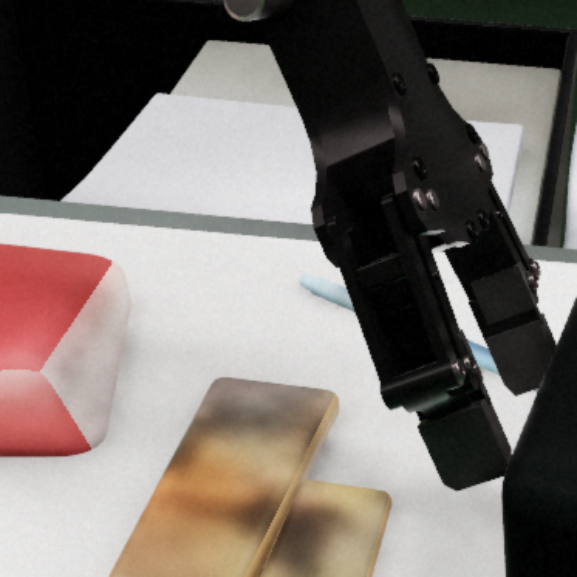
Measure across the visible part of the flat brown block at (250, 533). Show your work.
True size ≈ 7.9 cm
Endpoints: (145, 504), (374, 568)
Apparent size = √((374 − 145)² + (568 − 504)²) = 238 px
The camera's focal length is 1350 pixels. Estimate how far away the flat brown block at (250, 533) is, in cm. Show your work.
Distance from the camera = focal length × true size ÷ apparent size = 1350 × 7.9 ÷ 238 = 44.8 cm
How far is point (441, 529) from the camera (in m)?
0.45
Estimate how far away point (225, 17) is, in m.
0.99
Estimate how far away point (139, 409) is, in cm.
49.4
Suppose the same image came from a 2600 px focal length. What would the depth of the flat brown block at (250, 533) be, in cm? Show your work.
Distance from the camera = focal length × true size ÷ apparent size = 2600 × 7.9 ÷ 238 = 86.3 cm
